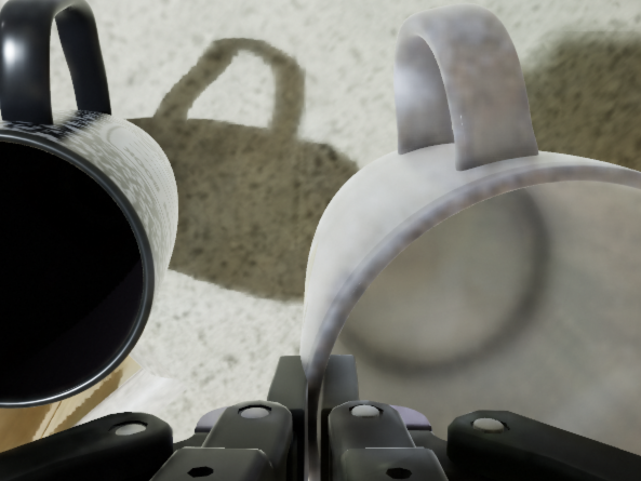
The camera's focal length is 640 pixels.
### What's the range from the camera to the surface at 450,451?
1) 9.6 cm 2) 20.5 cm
1)

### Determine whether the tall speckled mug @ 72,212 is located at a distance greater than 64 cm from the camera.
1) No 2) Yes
1)

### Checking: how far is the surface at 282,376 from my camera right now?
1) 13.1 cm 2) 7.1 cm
1)

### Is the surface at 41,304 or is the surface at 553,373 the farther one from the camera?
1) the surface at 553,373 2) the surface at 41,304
2)

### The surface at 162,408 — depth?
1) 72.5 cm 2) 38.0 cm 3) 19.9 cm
2)

